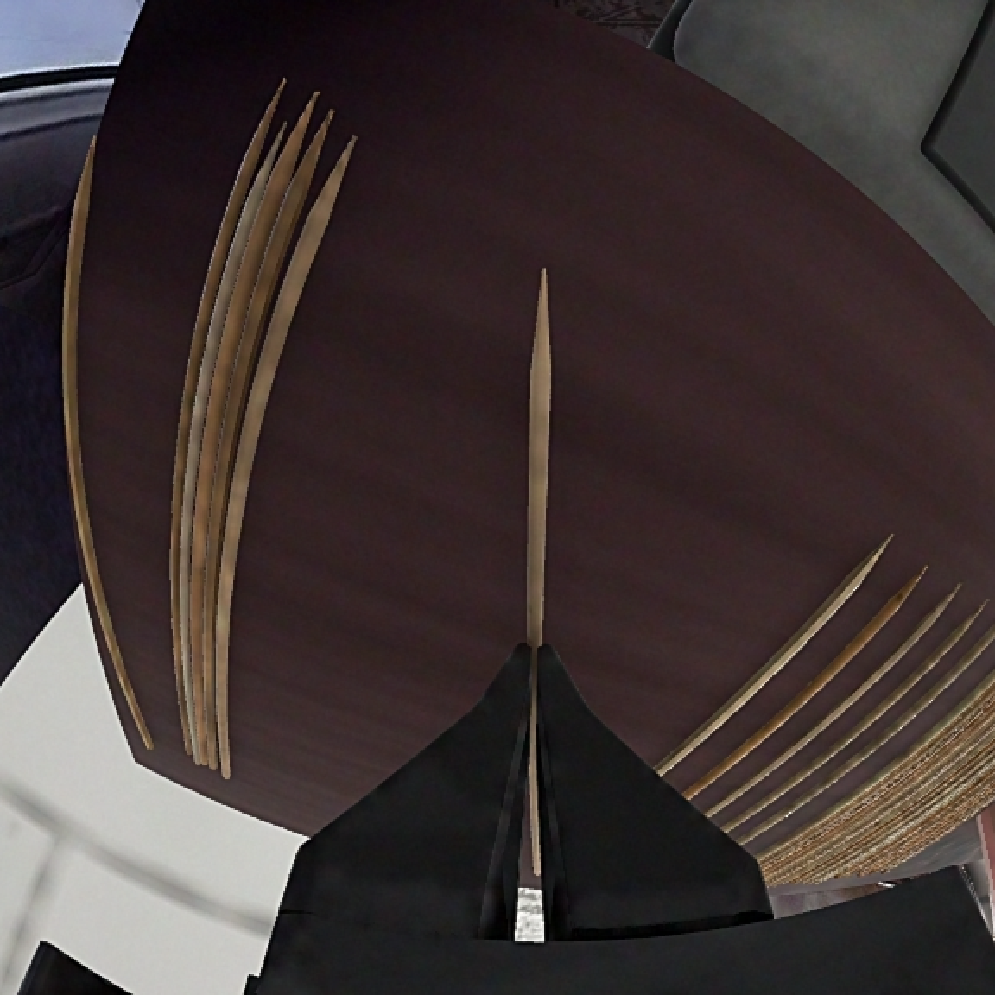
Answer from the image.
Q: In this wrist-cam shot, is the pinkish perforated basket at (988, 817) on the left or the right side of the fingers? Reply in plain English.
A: Pretty sure it's right.
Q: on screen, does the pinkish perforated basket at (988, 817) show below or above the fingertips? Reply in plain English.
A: The pinkish perforated basket at (988, 817) appears below the fingertips in the 2D image.
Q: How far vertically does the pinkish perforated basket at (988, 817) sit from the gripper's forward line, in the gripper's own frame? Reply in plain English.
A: Shift 0.242 m down to line up.
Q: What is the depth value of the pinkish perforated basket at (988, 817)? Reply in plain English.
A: That's 0.248 m.
